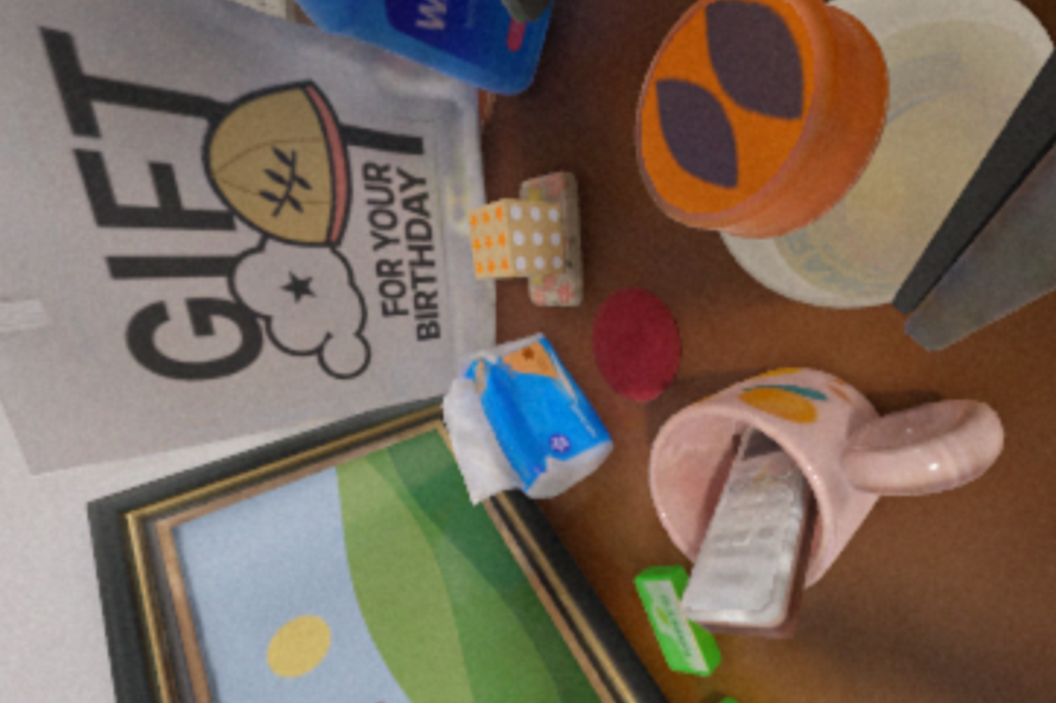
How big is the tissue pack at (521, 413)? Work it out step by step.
Actual size ≈ 14.4 cm
Opposite edges: (499, 344), (549, 495)
Size in the image = √((549 - 499)² + (495 - 344)²) = 159 px
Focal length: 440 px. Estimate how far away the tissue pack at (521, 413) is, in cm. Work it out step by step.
Distance = focal length · actual size / size in the image = 440 · 14.4 / 159 = 39.8 cm
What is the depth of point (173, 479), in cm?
41.9
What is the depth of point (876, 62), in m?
0.06
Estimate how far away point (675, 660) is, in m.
0.37
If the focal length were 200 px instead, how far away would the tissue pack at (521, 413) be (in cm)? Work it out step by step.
Distance = focal length · actual size / size in the image = 200 · 14.4 / 159 = 18.1 cm
